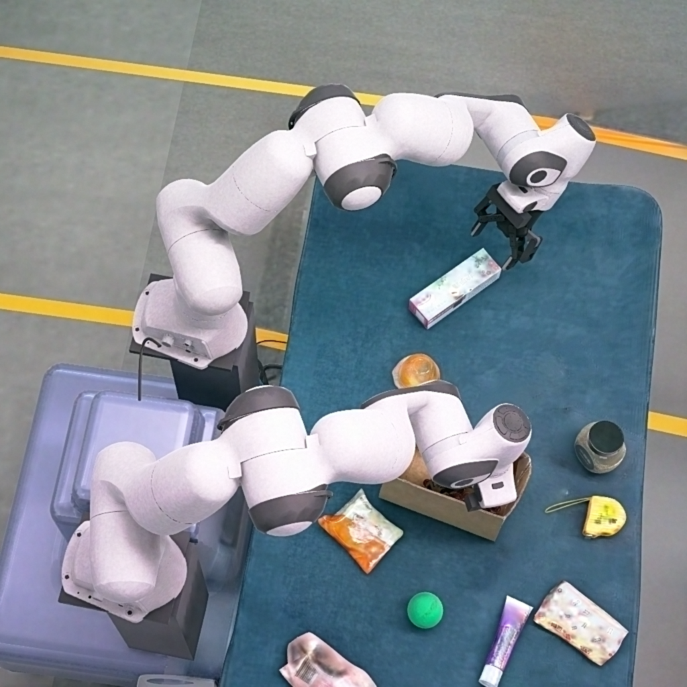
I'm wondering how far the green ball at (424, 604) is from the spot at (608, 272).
0.80 metres
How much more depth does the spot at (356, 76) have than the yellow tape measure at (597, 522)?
1.31 metres
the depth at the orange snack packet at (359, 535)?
2.43 metres
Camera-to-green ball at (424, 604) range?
2.34 metres
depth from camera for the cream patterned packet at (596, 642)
2.36 metres
